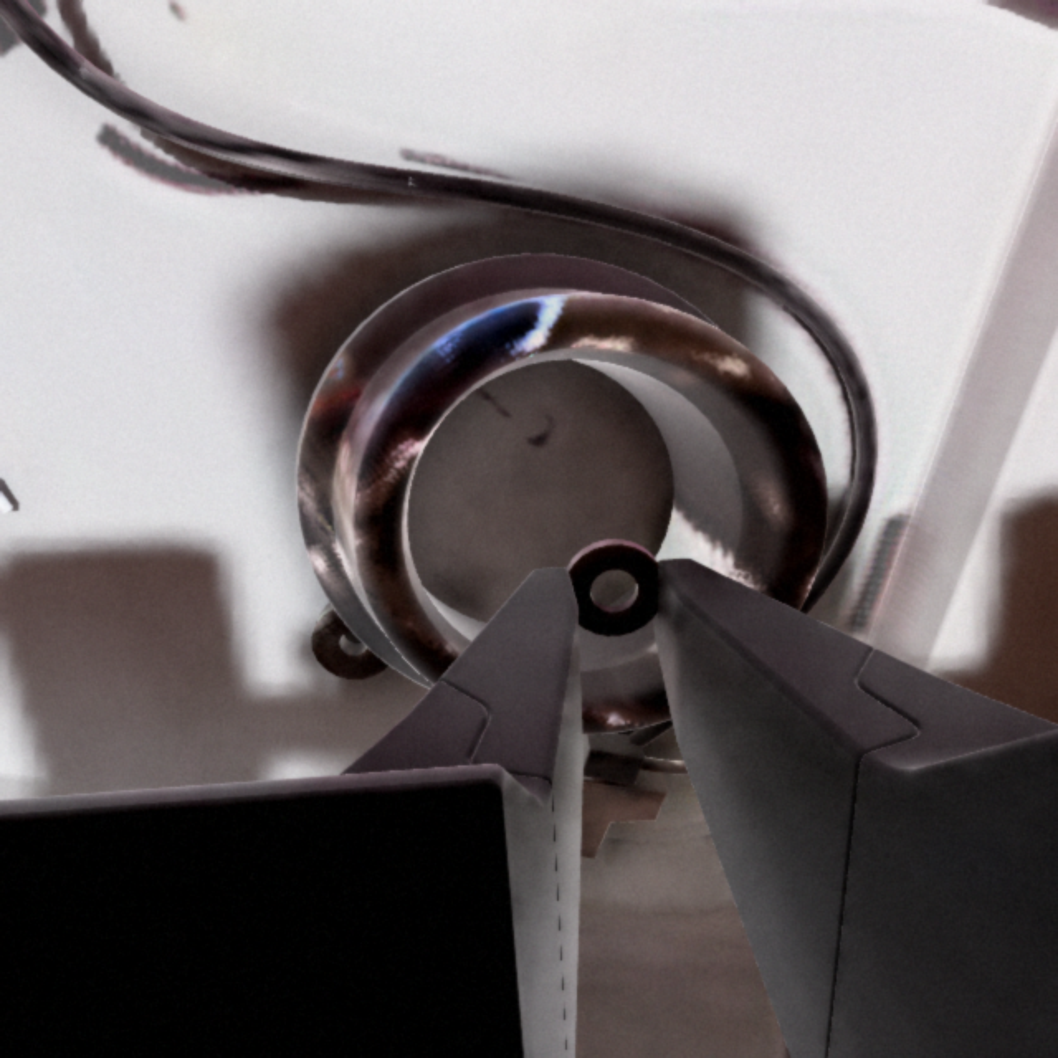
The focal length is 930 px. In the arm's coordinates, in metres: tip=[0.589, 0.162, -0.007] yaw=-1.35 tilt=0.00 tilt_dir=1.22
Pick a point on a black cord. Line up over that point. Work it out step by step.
Black cord: pixel (495, 195)
Where the gripper would land: (572, 487)
Error right in the image ≈ -0.009 m
Error up in the image ≈ 0.045 m
Image right, in the arm's axes = (cos(yaw), sin(yaw)) = (cos(-1.35), sin(-1.35)) = (0.219, -0.976)
Image up, in the arm's axes = (-sin(yaw), cos(yaw)) = (0.976, 0.219)
Move = error right * image right + error up * image up = -0.009 * (0.219, -0.976) + 0.045 * (0.976, 0.219) = (0.042, 0.019) m
Target = tip + move = (0.589, 0.162) + (0.042, 0.019) = (0.631, 0.181) m
Distance to move = sqrt(0.042^2 + 0.019^2) = 0.046 m
Lined up already (within 0.02 m)? 0.046 >= 0.02, so no
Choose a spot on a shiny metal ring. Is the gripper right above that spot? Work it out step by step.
Shiny metal ring: pixel (762, 543)
Where the gripper would land: (572, 487)
Error right in the image ≈ 0.024 m
Error up in the image ≈ 0.000 m
Image right, in the arm's axes = (cos(yaw), sin(yaw)) = (cos(-1.35), sin(-1.35)) = (0.219, -0.976)
Image up, in the arm's axes = (-sin(yaw), cos(yaw)) = (0.976, 0.219)
Move = error right * image right + error up * image up = 0.024 * (0.219, -0.976) + 0.000 * (0.976, 0.219) = (0.005, -0.023) m
Target = tip + move = (0.589, 0.162) + (0.005, -0.023) = (0.594, 0.139) m
Distance to move = sqrt(0.005^2 + (-0.023)^2) = 0.024 m
Lined up (within 0.02 m)? 0.024 >= 0.02, so no
